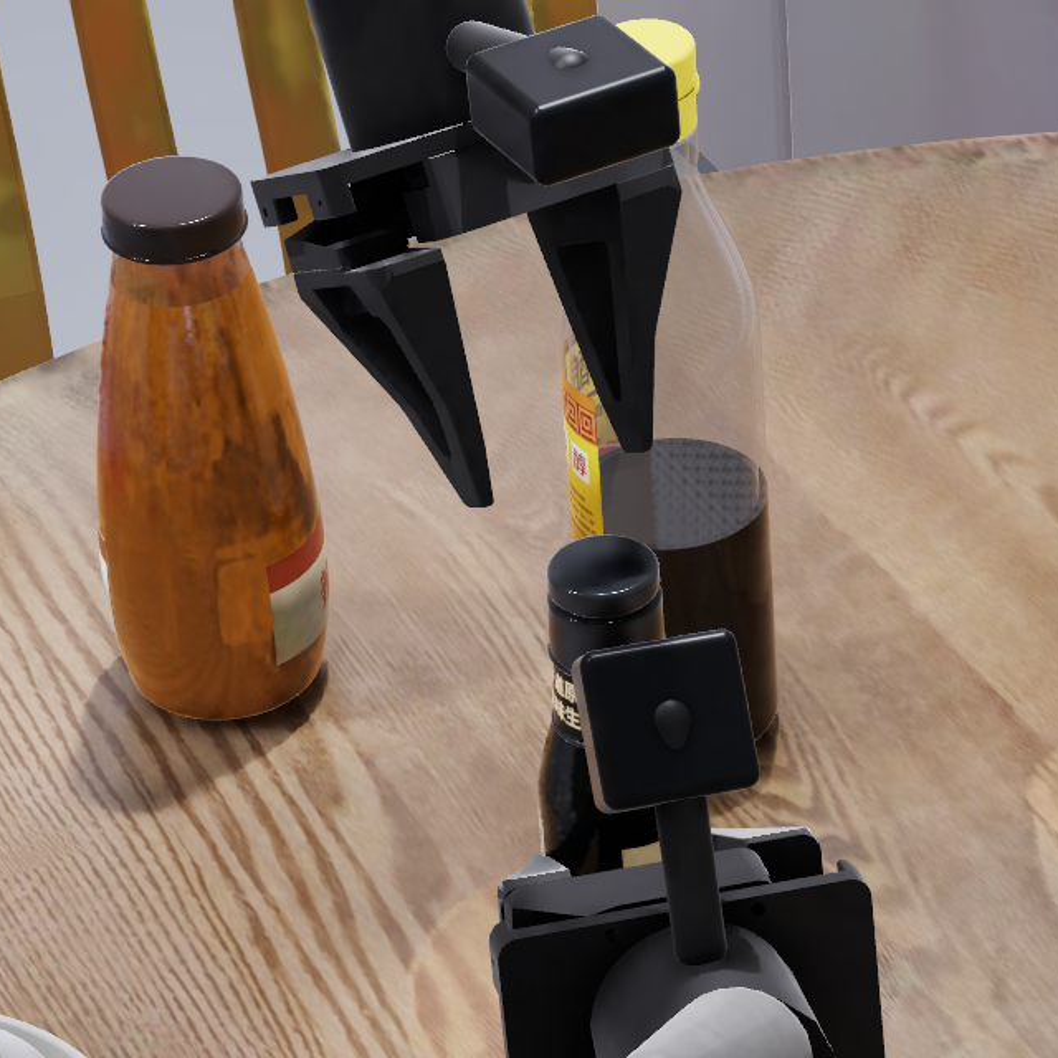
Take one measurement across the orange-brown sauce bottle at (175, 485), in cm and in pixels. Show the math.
True size: about 7.1 cm
Endpoints: (97, 494), (312, 471)
Apparent size = sqrt((312 - 97)^2 + (494 - 471)^2) = 216 px
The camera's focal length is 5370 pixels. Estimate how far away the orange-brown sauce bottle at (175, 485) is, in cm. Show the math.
Depth = focal length * true size / apparent size = 5370 * 7.1 / 216 = 176.5 cm
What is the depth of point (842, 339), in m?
1.97
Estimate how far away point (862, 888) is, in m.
1.43
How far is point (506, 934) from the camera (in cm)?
141.9
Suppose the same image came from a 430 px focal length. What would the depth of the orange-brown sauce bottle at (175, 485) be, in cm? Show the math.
Depth = focal length * true size / apparent size = 430 * 7.1 / 216 = 14.1 cm
